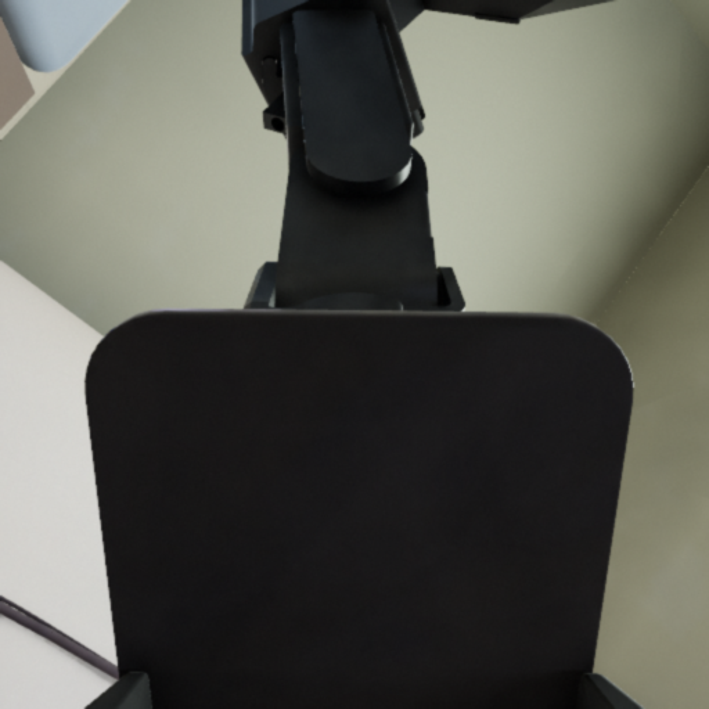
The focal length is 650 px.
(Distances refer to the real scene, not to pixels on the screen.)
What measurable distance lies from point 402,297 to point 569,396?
0.478 feet

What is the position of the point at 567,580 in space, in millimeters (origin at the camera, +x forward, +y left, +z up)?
(95, -31, -33)

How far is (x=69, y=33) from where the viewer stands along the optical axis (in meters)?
1.040

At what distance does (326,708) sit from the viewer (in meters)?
0.102

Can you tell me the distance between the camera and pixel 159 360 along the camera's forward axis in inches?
3.35

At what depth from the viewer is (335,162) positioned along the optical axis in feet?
0.848

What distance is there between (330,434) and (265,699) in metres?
0.046

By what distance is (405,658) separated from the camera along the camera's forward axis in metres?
0.099

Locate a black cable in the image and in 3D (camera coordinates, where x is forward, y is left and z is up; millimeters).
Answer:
[82, 651], at (498, 208, -227)

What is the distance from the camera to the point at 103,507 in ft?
0.301

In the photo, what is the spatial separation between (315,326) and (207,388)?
0.017 metres

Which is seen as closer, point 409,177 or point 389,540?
point 389,540

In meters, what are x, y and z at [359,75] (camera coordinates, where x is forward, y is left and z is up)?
(0.302, -0.002, 0.129)

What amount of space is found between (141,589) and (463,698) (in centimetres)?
5.2

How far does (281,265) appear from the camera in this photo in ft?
0.764

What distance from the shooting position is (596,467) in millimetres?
90

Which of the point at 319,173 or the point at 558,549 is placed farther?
the point at 319,173

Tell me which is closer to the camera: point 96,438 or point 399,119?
point 96,438
